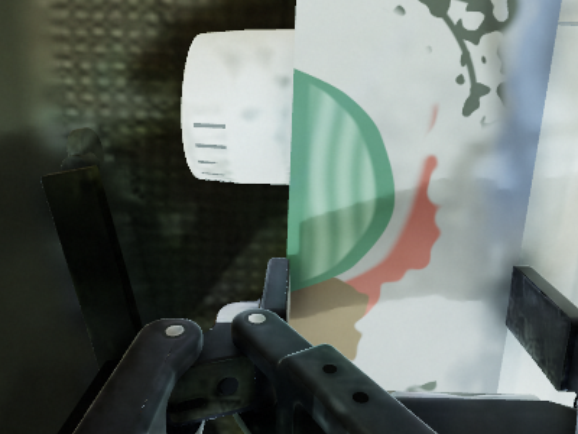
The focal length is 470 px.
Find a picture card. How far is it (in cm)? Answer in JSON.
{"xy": [418, 291], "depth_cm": 15.7}
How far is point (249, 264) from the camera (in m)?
0.820
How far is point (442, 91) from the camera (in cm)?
14.1
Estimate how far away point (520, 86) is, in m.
0.141
